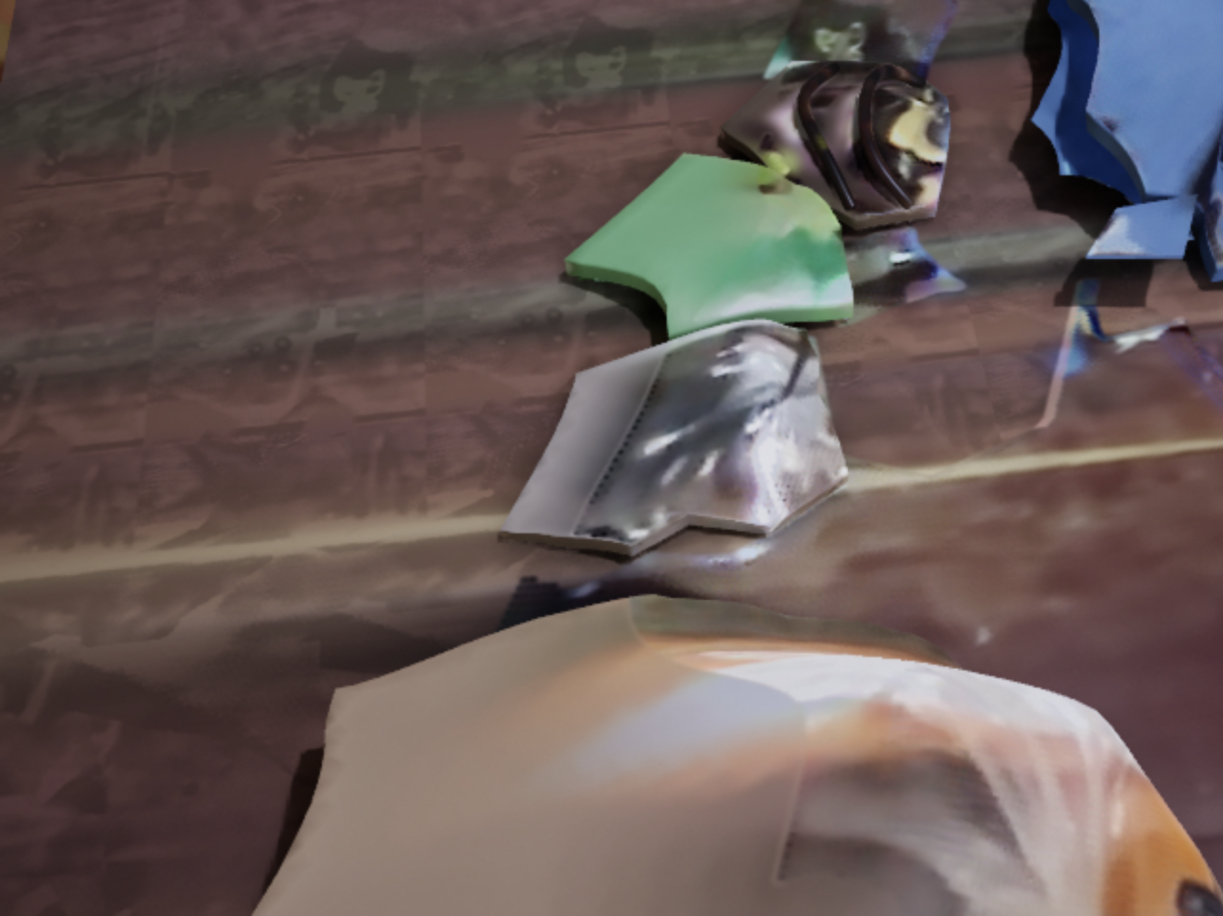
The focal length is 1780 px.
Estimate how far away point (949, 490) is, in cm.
70.3
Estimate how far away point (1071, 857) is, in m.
0.508
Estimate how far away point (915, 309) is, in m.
0.757
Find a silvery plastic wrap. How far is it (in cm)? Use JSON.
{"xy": [629, 421], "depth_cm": 70.9}
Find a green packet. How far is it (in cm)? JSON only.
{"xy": [738, 267], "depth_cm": 74.2}
